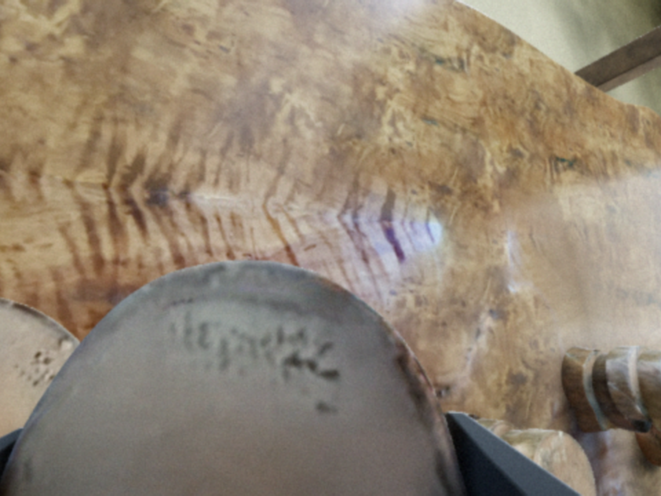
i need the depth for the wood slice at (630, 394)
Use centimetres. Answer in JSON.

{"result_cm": 43}

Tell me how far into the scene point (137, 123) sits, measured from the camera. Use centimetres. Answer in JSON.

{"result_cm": 28}

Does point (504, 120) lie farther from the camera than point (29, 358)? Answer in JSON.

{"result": true}

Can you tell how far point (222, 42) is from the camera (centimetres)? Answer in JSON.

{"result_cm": 34}

